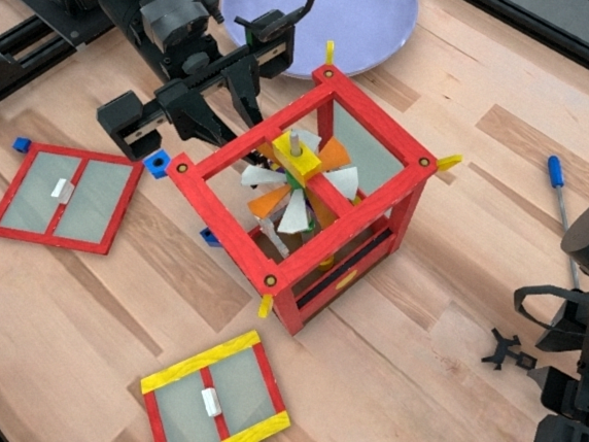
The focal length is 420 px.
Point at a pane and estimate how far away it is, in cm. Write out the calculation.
Position in the image: (229, 403)
Endpoints: (150, 424), (274, 378)
Span in the image = sqrt((274 - 150)^2 + (424 - 378)^2) = 132 px
Real span ≈ 11.2 cm
Depth = focal length * real span / span in the image = 420 * 11.2 / 132 = 35.6 cm
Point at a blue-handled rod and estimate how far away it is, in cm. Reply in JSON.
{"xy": [554, 166], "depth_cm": 46.8}
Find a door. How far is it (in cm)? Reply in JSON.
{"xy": [79, 202], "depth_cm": 45.4}
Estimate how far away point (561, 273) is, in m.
0.43
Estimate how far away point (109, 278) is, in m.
0.42
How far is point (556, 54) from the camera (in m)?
0.56
